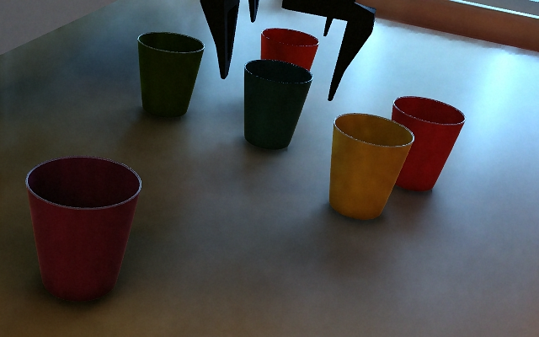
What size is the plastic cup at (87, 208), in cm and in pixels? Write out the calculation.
Actual size ≈ 10.5 cm
Opposite edges: (79, 155), (101, 297)
Size in the image = sqrt((101 - 79)^2 + (297 - 155)^2) = 144 px
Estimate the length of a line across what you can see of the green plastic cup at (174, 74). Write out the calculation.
Actual size ≈ 6.6 cm
Opposite edges: (139, 74), (196, 74)
Size in the image = 196 - 139 = 57 px
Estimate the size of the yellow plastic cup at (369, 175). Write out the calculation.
Actual size ≈ 10.6 cm
Opposite edges: (366, 219), (375, 115)
Size in the image = sqrt((375 - 366)^2 + (219 - 115)^2) = 104 px
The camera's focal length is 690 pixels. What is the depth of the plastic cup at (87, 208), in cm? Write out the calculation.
Depth = focal length * actual size / size in the image = 690 * 10.5 / 144 = 50.3 cm
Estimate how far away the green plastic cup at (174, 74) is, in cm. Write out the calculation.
Depth = focal length * actual size / size in the image = 690 * 6.6 / 57 = 79.9 cm
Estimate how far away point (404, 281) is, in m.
0.59
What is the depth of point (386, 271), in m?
0.60
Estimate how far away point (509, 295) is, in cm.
59.8
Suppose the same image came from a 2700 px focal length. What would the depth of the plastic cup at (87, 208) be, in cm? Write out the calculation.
Depth = focal length * actual size / size in the image = 2700 * 10.5 / 144 = 196.9 cm
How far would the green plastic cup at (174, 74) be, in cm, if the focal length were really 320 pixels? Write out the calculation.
Depth = focal length * actual size / size in the image = 320 * 6.6 / 57 = 37.1 cm
